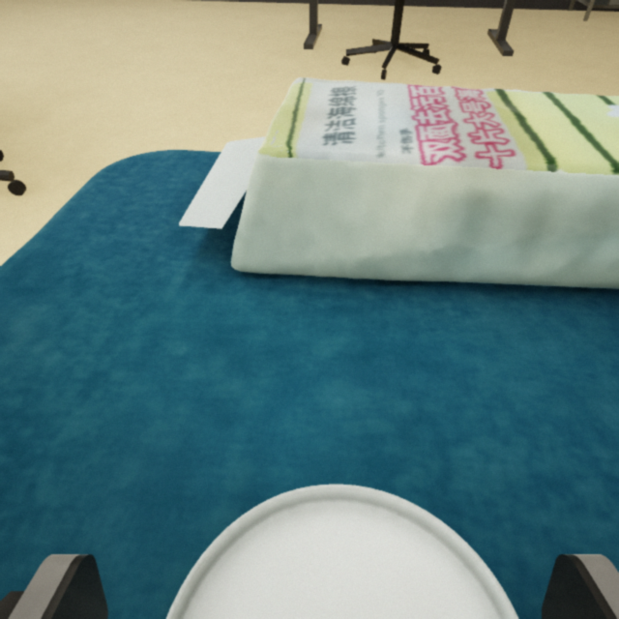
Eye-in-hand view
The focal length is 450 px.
1. Along the approach axis only, how far from the fingertips to the spot at pixel [230, 382]? Report lengths in m. Leave out the unit.
0.113
2. Hey, is the spot at pixel [95, 250] within 0.3 m of your fingertips right now? Write 1 for yes and 0 for no.
1
3. I need to line up with the spot at pixel [230, 382]. How far sideways? Report lengths in m. Leave out the unit. Use signs: + is left.
0.039
